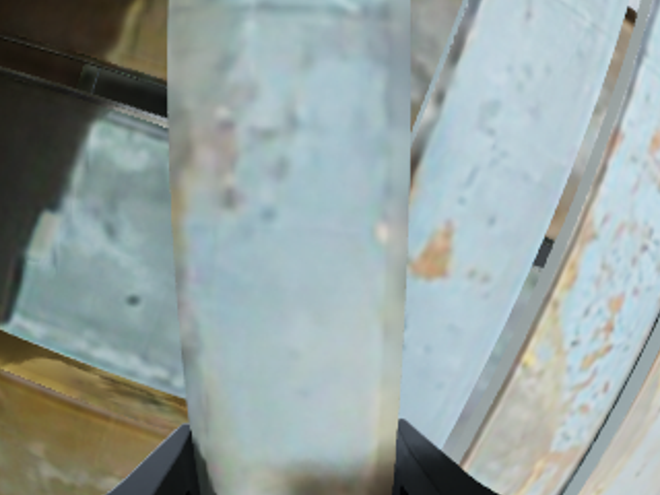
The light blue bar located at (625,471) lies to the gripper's right.
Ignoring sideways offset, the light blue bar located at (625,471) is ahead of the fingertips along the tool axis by two centimetres.
